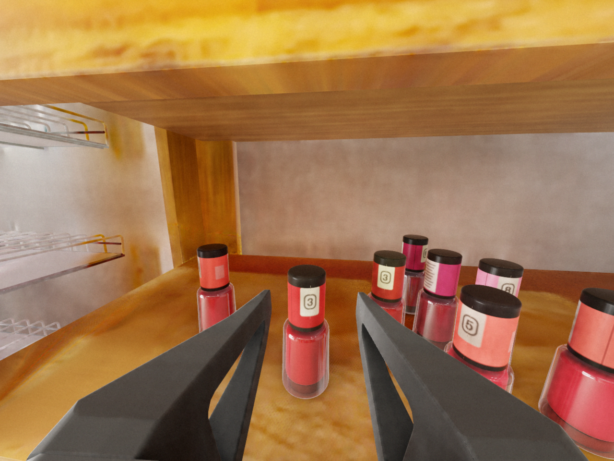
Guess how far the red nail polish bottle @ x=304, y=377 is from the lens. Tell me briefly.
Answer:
Somewhere near 12.6 cm.
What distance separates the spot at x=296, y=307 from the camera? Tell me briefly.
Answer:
12.3 cm from the camera.
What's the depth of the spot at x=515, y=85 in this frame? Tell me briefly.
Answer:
Roughly 16.3 cm.
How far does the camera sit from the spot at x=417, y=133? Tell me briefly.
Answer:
31.9 cm, roughly.
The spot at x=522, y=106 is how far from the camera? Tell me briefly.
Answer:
20.8 cm, roughly.
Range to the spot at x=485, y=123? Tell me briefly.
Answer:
Somewhere near 26.6 cm.
